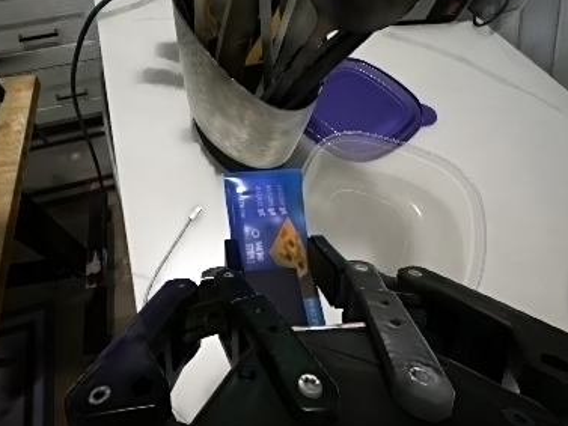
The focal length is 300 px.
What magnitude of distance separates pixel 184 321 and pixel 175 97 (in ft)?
1.196

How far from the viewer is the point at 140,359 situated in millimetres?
75

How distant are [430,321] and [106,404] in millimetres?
122

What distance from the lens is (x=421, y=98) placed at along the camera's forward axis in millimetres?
462

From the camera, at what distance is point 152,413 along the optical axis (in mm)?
64

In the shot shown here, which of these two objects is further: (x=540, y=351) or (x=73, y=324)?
(x=73, y=324)

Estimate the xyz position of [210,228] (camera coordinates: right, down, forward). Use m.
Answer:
(-0.088, 0.016, 0.313)

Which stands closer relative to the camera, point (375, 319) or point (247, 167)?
point (375, 319)

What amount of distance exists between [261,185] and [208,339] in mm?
169

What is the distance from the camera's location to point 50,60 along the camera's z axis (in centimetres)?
96.2

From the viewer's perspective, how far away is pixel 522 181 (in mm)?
423

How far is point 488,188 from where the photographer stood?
0.408m

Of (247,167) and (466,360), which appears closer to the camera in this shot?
(466,360)

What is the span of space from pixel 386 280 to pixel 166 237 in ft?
0.767

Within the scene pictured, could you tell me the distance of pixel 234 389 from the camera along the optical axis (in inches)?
2.91

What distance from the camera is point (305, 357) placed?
0.078 metres

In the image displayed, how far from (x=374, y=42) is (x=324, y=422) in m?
0.558

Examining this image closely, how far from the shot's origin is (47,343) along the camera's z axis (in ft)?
3.073

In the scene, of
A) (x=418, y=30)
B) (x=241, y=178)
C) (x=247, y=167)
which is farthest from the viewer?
(x=418, y=30)

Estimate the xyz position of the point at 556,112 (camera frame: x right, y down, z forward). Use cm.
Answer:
(35.0, -14.2, 49.2)

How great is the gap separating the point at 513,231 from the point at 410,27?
366mm

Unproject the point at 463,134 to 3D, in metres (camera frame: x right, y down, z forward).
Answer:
(0.216, -0.105, 0.443)

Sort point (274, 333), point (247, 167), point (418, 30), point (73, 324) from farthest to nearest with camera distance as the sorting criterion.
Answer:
point (73, 324)
point (418, 30)
point (247, 167)
point (274, 333)
